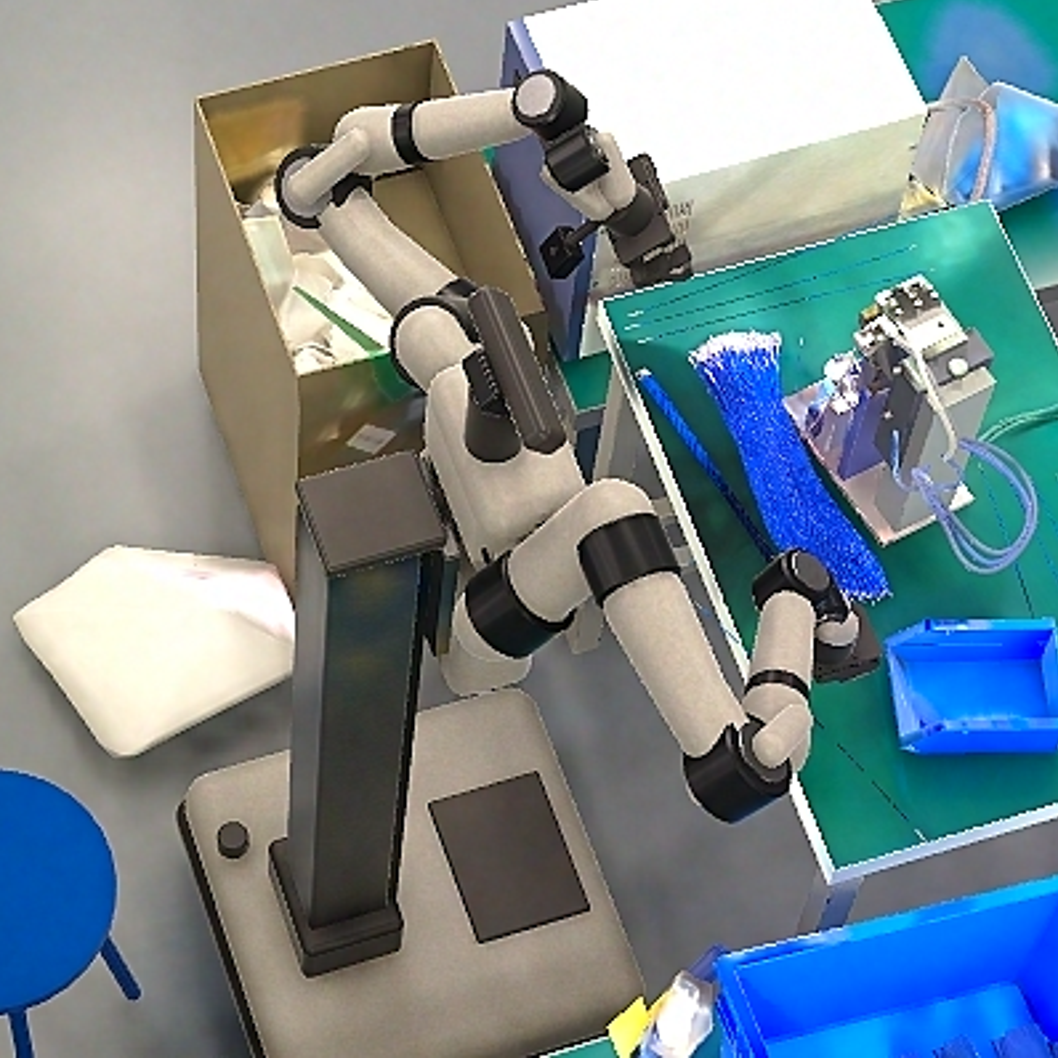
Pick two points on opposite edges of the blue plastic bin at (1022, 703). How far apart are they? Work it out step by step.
True size ≈ 14.3 cm
Edges: (979, 620), (979, 752)
Size in the image = 752 - 620 = 132 px
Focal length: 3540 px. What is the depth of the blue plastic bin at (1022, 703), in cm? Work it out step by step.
Distance from the camera = focal length · true size / size in the image = 3540 · 14.3 / 132 = 383.5 cm
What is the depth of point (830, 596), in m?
3.57
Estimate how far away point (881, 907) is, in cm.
465.6
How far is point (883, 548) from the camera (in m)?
3.98
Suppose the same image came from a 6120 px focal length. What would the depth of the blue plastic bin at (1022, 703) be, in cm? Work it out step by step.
Distance from the camera = focal length · true size / size in the image = 6120 · 14.3 / 132 = 663.0 cm
